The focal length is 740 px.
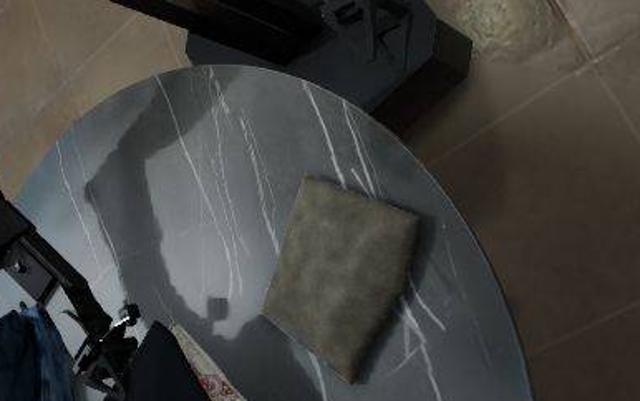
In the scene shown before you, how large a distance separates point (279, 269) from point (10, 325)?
64.6 cm

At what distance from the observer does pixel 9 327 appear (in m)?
1.466

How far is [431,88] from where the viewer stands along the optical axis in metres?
1.779

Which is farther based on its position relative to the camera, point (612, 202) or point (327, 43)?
point (327, 43)

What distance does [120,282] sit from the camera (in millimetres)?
1396

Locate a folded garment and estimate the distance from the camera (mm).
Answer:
(335, 302), 1073 mm

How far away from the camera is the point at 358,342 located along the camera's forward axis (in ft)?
3.522

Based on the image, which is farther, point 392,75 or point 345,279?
point 392,75

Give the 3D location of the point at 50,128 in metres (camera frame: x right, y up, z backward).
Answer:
(-1.014, 0.272, -2.779)

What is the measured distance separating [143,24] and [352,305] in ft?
5.845

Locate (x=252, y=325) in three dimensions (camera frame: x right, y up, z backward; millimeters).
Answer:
(-110, -205, -1215)

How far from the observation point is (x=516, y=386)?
97.0 centimetres

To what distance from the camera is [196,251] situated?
1.295 metres

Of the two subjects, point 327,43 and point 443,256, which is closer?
point 443,256

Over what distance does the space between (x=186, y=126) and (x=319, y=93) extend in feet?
0.944

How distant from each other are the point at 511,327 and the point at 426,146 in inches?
38.73

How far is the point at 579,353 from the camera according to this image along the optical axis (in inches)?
65.74

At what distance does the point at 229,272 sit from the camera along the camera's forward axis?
1.250 metres
